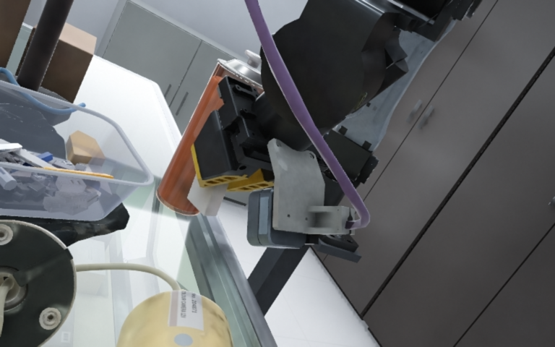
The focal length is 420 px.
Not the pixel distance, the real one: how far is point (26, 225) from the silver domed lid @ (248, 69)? 25.3 cm
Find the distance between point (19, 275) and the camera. 20.6 cm
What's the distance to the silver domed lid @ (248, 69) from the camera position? 40.5 cm
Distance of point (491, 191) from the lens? 185.0 cm
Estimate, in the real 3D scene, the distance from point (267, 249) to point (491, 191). 150.4 cm
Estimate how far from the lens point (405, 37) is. 49.7 cm
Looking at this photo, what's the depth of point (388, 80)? 28.2 cm
